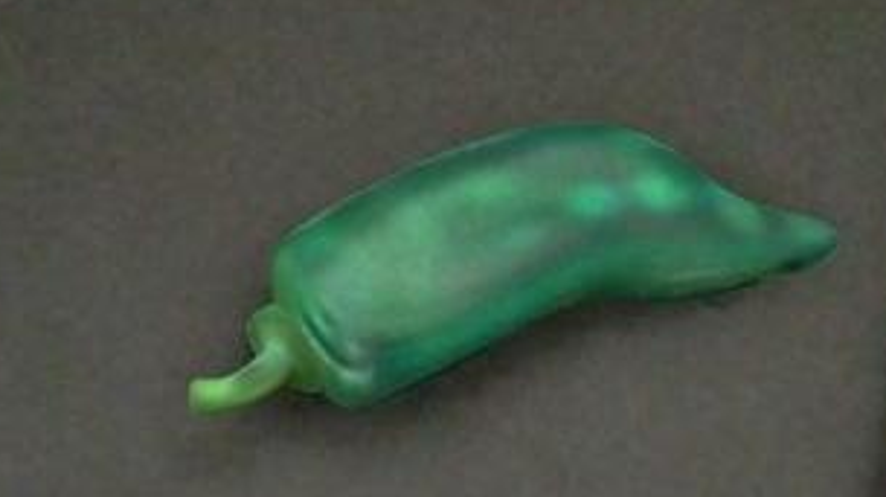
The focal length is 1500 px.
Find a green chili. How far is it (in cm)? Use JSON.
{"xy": [495, 219], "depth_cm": 22.6}
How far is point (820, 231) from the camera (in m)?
0.252
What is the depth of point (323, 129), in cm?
25.6
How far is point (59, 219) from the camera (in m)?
0.244
